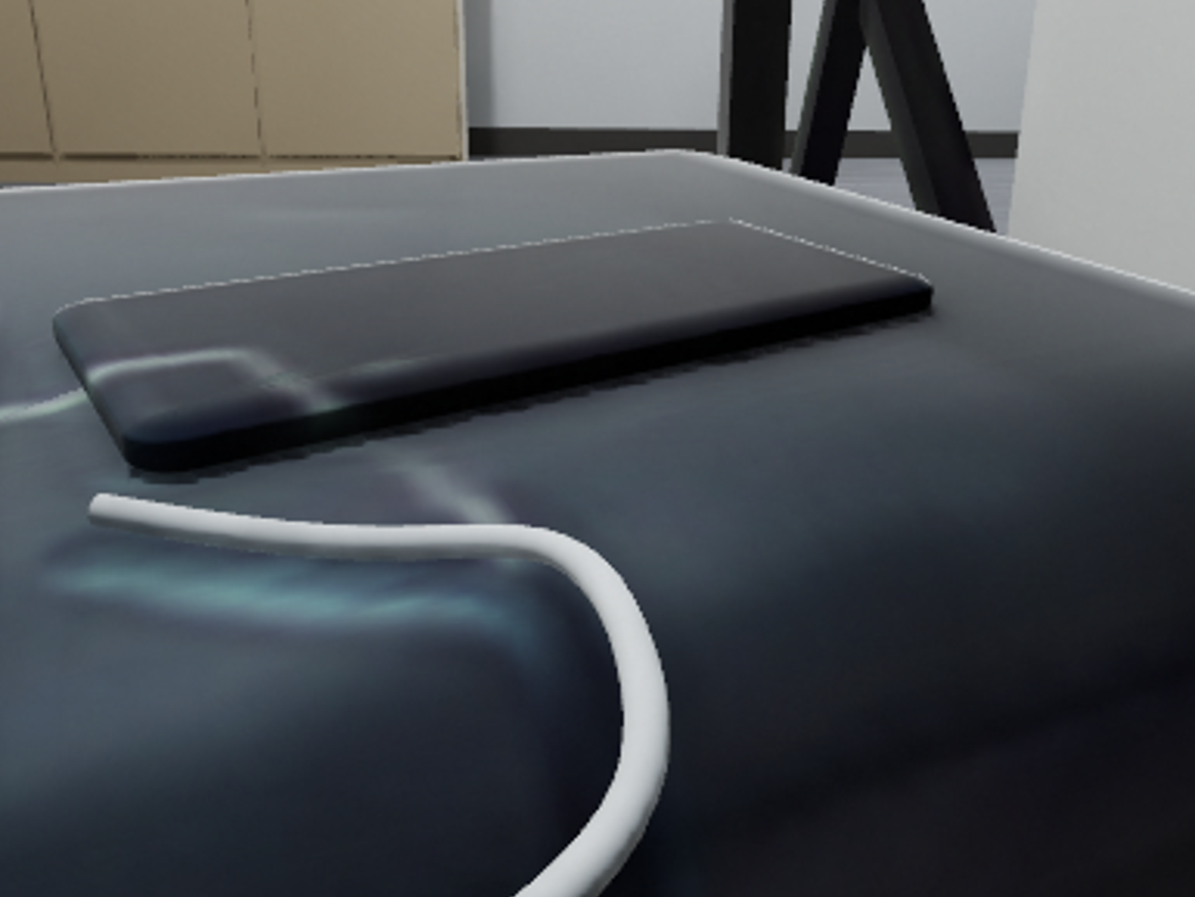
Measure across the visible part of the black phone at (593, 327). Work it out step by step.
Real span ~ 16.7 cm
Edges: (87, 392), (930, 284)
Span in the image = sqrt((930 - 87)**2 + (392 - 284)**2) = 850 px
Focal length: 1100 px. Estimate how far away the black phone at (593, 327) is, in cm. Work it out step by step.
Distance from the camera = focal length * real span / span in the image = 1100 * 16.7 / 850 = 21.6 cm
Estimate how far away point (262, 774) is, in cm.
11.7
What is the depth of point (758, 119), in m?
0.644
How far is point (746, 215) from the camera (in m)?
0.350
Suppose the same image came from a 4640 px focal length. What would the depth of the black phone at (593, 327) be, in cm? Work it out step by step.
Distance from the camera = focal length * real span / span in the image = 4640 * 16.7 / 850 = 91.2 cm
